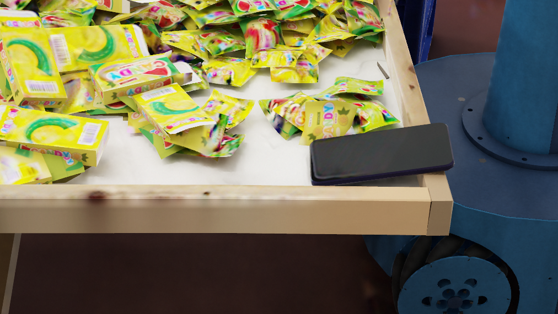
Between point (492,212) and the black phone seen at (393,150), the object deeper in the scene is point (492,212).
Taking depth into account, the yellow candy box seen at (179,116) and the black phone seen at (393,150) are 0.8 feet apart.
In camera coordinates, the yellow candy box seen at (179,116) has a depth of 4.4 feet.
